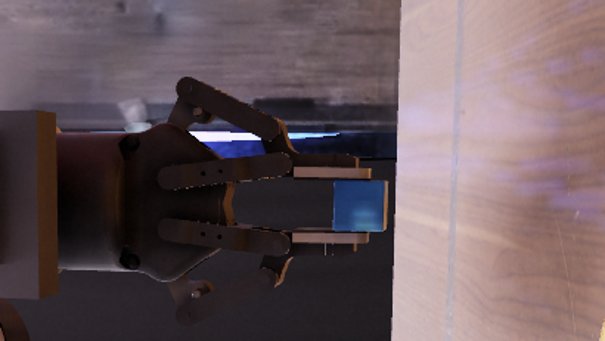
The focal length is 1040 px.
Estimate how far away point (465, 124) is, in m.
0.729
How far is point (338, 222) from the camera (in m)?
0.524
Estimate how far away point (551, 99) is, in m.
0.555
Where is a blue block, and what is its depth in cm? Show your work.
Location: (363, 202)
Edge pixels: (333, 205), (388, 205)
Size in pixels = 388 - 333 = 55 px
Actual size ≈ 2.7 cm
Distance from the camera = focal length · actual size / size in pixels = 1040 · 2.7 / 55 = 51.1 cm
